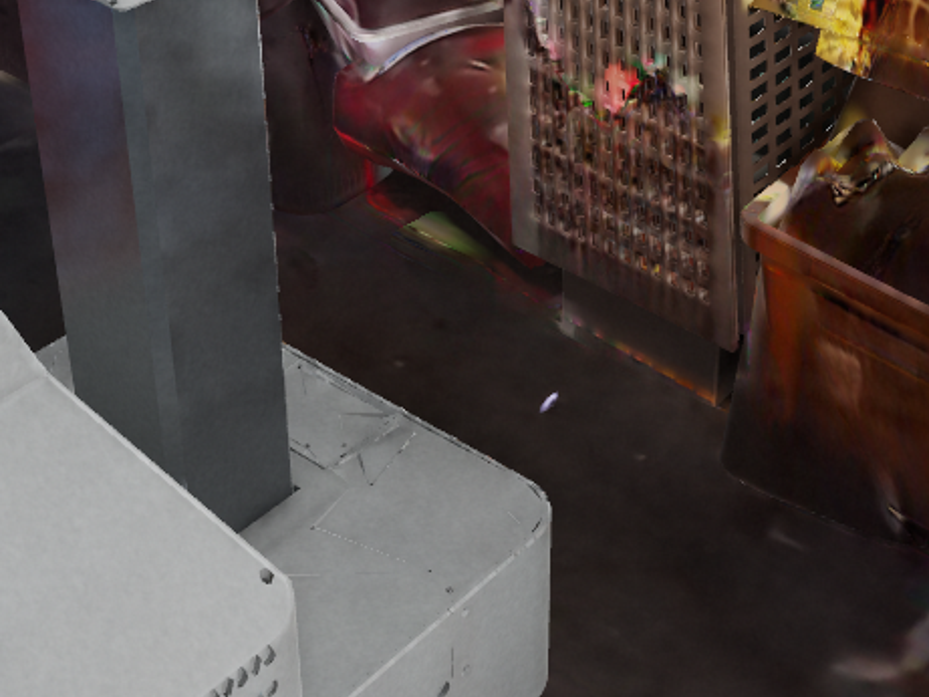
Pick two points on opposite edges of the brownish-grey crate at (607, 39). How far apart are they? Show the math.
True size ≈ 31.8 cm
Edge pixels: (504, 31), (801, 157)
Apparent size = √((801 - 504)² + (157 - 31)²) = 323 px
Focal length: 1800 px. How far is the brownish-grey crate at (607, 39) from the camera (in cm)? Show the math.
Distance = focal length · true size / apparent size = 1800 · 31.8 / 323 = 177.2 cm
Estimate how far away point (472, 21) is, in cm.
206.2
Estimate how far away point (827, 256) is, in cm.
164.7
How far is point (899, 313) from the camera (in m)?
1.600
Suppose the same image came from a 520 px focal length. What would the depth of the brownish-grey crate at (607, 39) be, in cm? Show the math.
Distance = focal length · true size / apparent size = 520 · 31.8 / 323 = 51.2 cm
